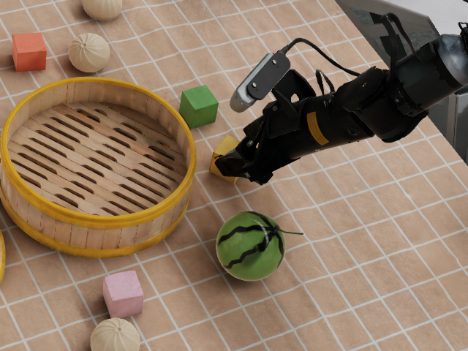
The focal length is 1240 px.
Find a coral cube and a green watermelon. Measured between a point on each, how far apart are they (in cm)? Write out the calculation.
Coral cube: at (36, 50), depth ≈ 152.5 cm
Green watermelon: at (261, 239), depth ≈ 133.5 cm
Difference across the image ≈ 35.1 cm
Depth difference = 152.5 − 133.5 = 19.0 cm
Straight-line distance = √(difference across the image² + depth difference²) = √(35.1² + 19.0²) = 39.9 cm
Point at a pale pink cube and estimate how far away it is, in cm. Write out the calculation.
Pixel: (127, 289)
Opposite edges: (117, 272), (128, 316)
Size in the image = √((128 − 117)² + (316 − 272)²) = 45 px
Physical size ≈ 4.9 cm
Distance from the camera = focal length × physical size / size in the image = 1240 × 4.9 / 45 = 135.0 cm
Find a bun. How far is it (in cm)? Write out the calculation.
Pixel: (96, 55)
Opposite edges: (68, 52), (109, 52)
Size in the image = 109 − 68 = 41 px
Physical size ≈ 5.1 cm
Distance from the camera = focal length × physical size / size in the image = 1240 × 5.1 / 41 = 154.2 cm
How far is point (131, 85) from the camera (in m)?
1.466
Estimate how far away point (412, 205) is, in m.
1.504
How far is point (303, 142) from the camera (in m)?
1.353
